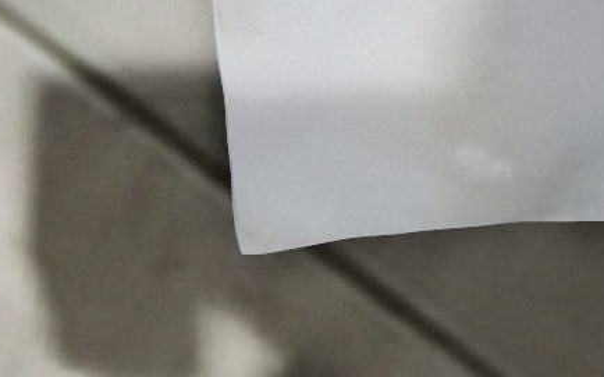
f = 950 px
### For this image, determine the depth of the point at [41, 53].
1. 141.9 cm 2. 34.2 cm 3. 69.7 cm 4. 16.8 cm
4

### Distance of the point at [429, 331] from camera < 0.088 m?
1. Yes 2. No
2

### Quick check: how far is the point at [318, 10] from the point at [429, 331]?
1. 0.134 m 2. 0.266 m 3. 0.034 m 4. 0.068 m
4

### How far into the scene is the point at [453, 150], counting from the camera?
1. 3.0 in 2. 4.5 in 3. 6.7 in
3

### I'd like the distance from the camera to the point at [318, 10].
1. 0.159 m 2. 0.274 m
1

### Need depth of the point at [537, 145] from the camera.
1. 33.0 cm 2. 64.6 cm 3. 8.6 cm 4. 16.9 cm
4

